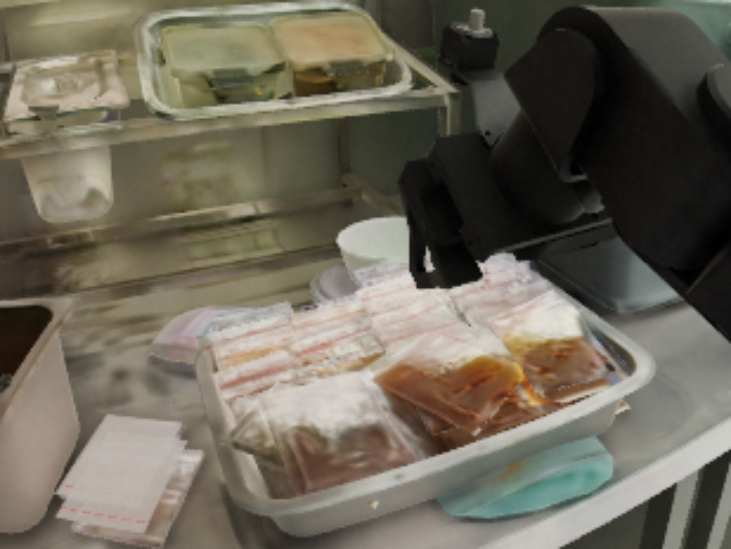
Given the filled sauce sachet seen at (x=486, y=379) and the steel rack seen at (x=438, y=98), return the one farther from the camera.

steel rack

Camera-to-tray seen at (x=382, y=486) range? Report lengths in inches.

15.1

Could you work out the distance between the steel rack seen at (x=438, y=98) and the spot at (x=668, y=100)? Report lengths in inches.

17.1

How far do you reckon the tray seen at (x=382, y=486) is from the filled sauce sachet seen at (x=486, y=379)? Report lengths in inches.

4.7

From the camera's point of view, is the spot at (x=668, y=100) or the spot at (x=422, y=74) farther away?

spot at (x=422, y=74)

